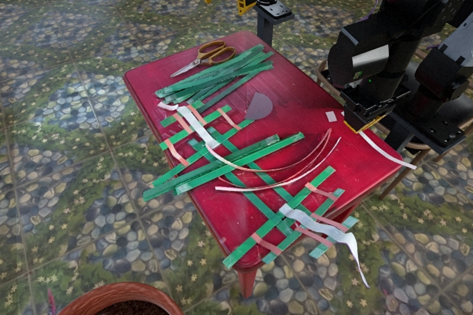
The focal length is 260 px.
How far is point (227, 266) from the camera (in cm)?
42.5
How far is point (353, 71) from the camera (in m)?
0.342
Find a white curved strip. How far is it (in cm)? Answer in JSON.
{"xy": [218, 188], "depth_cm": 50.1}
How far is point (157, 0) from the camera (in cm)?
192.9
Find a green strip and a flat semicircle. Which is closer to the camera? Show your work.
Green strip: at (153, 191), depth ~ 49.3 cm
Flat semicircle: at (262, 107), depth ~ 62.4 cm
Comparison: 49.3 < 62.4
Closer: green strip
